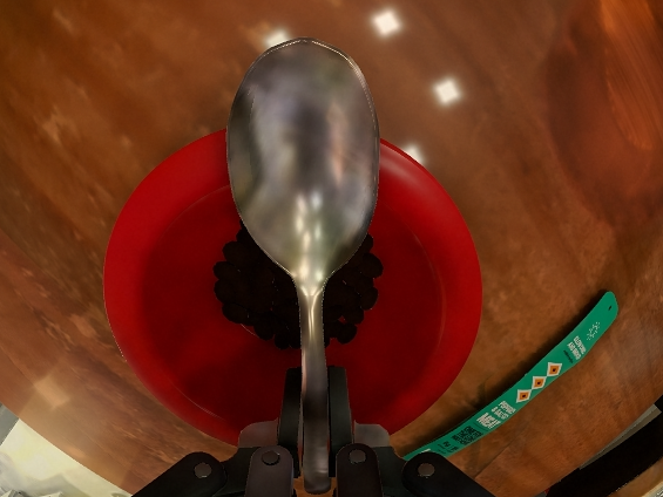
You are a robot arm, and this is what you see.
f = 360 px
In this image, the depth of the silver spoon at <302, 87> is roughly 0.083 m.
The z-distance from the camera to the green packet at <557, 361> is 0.197 m.
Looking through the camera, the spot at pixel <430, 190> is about 0.113 m away.
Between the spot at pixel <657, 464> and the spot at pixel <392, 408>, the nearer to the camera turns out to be the spot at pixel <392, 408>.
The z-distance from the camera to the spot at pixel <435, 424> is 0.227 m.
